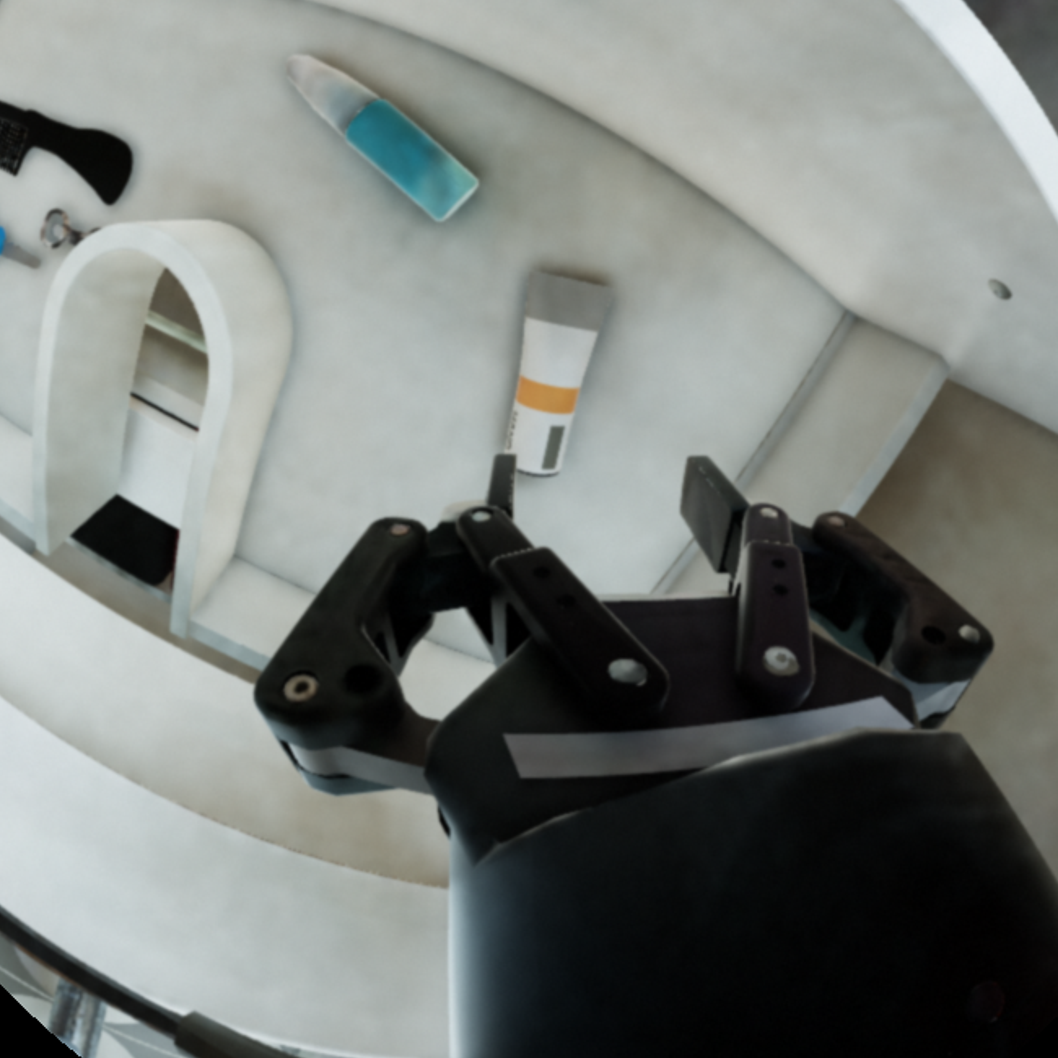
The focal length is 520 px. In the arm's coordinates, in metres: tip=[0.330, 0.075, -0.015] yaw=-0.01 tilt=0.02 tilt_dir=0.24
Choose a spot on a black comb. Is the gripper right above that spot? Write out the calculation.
Black comb: at (75, 147)
Spot straight below the gripper: (568, 401)
Error right in the picture ≈ -0.290 m
Error up in the picture ≈ 0.162 m
Picture right, in the arm's axes = (cos(yaw), sin(yaw)) = (cos(-0.01), sin(-0.01)) = (1.000, -0.010)
Picture up, in the arm's axes = (-sin(yaw), cos(yaw)) = (0.010, 1.000)
Move = error right × picture right + error up × picture up = -0.290 × (1.000, -0.010) + 0.162 × (0.010, 1.000) = (-0.288, 0.165) m
Target = tip + move = (0.330, 0.075) + (-0.288, 0.165) = (0.042, 0.240) m
Distance to move = √((-0.288)² + 0.165²) = 0.332 m
Lined up (within 0.02 m)? 0.332 ≥ 0.02, so no
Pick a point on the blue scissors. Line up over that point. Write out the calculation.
Blue scissors: at (7, 253)
Spot straight below the gripper: (568, 401)
Error right in the picture ≈ -0.366 m
Error up in the picture ≈ 0.111 m
Picture right, in the arm's axes = (cos(yaw), sin(yaw)) = (cos(-0.01), sin(-0.01)) = (1.000, -0.010)
Picture up, in the arm's axes = (-sin(yaw), cos(yaw)) = (0.010, 1.000)
Move = error right × picture right + error up × picture up = -0.366 × (1.000, -0.010) + 0.111 × (0.010, 1.000) = (-0.365, 0.115) m
Target = tip + move = (0.330, 0.075) + (-0.365, 0.115) = (-0.035, 0.190) m
Distance to move = √((-0.365)² + 0.115²) = 0.383 m
Lined up before moving (within 0.02 m)? 0.383 ≥ 0.02, so no
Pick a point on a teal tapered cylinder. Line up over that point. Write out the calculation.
Teal tapered cylinder: at (409, 147)
Spot straight below the gripper: (568, 401)
Error right in the picture ≈ -0.074 m
Error up in the picture ≈ 0.117 m
Picture right, in the arm's axes = (cos(yaw), sin(yaw)) = (cos(-0.01), sin(-0.01)) = (1.000, -0.010)
Picture up, in the arm's axes = (-sin(yaw), cos(yaw)) = (0.010, 1.000)
Move = error right × picture right + error up × picture up = -0.074 × (1.000, -0.010) + 0.117 × (0.010, 1.000) = (-0.073, 0.118) m
Target = tip + move = (0.330, 0.075) + (-0.073, 0.118) = (0.257, 0.193) m
Distance to move = √((-0.073)² + 0.118²) = 0.139 m
Lined up before moving (within 0.02 m)? 0.139 ≥ 0.02, so no
